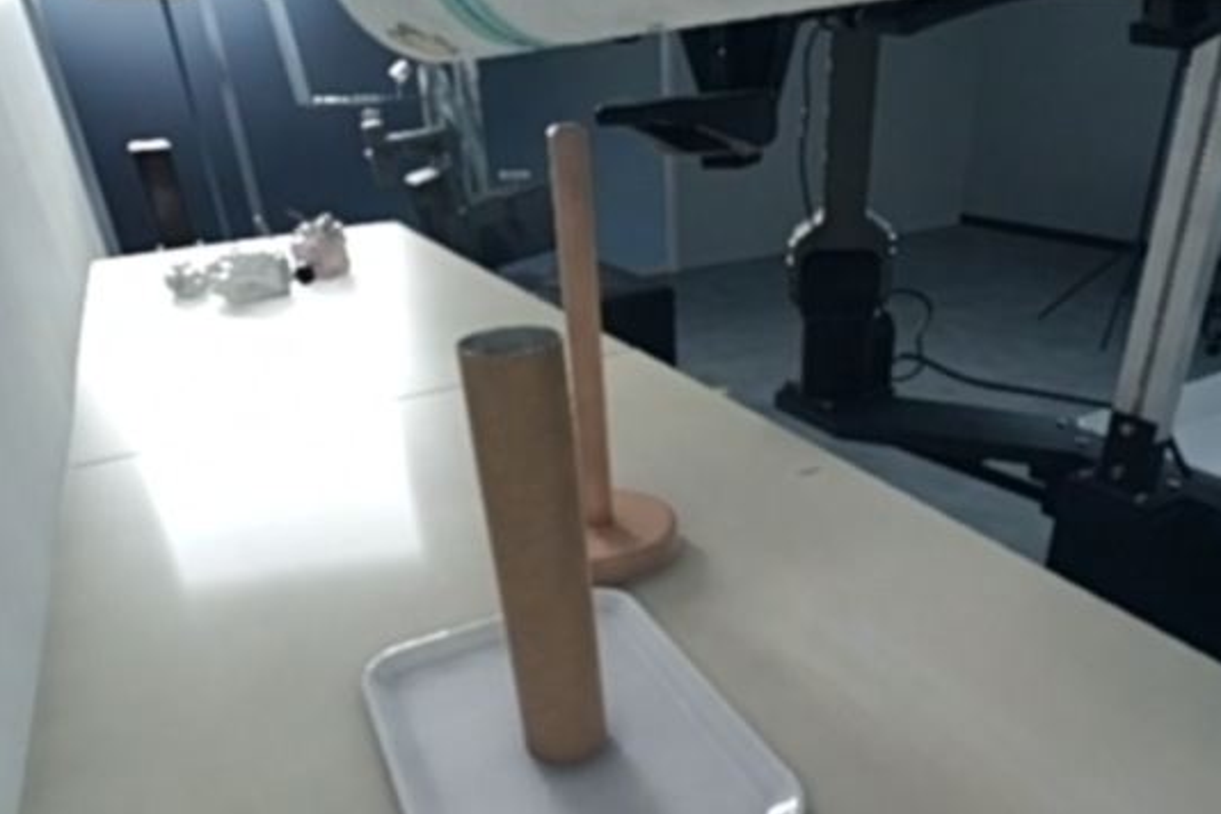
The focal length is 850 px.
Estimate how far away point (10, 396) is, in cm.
75.7
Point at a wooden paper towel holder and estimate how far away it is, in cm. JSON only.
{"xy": [643, 538], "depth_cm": 68.2}
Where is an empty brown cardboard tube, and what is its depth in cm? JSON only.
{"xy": [520, 444], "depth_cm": 39.7}
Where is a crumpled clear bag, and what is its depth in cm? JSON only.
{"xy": [268, 270], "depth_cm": 149.2}
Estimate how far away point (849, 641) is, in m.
0.591
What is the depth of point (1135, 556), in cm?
68.9
